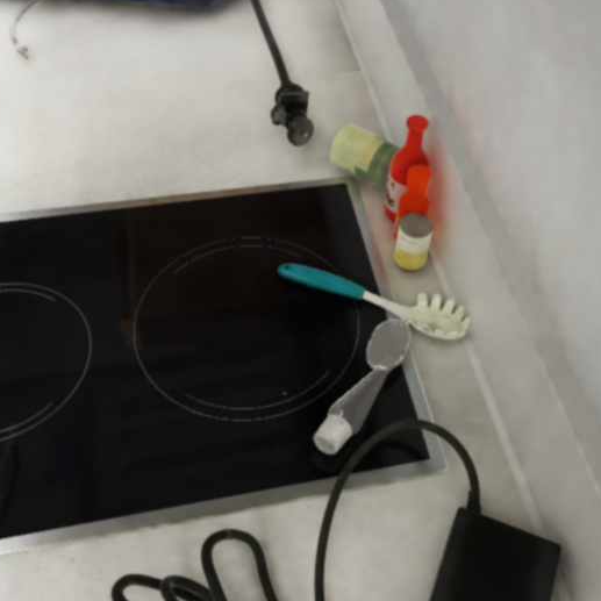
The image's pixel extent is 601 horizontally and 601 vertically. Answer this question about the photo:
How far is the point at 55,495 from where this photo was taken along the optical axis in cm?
52.9

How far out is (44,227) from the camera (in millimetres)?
674

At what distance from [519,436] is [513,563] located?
0.303 ft

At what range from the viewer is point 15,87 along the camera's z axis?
0.795m

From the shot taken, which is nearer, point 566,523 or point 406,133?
point 566,523

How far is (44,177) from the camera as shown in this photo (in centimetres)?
71.7

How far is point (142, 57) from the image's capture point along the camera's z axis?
83.1cm

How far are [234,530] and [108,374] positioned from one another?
0.560ft

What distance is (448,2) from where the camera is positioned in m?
0.600

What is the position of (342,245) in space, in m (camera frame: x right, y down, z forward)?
(0.036, -0.048, 0.665)

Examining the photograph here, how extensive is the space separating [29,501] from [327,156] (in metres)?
0.401

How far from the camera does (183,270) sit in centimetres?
64.7

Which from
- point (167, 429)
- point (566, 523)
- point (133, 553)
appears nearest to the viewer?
point (566, 523)

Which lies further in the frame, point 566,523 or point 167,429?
point 167,429

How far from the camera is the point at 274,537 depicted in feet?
1.697

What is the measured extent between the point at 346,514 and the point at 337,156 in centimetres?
33.1

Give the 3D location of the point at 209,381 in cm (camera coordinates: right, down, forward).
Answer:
(-6.7, 6.0, 58.2)
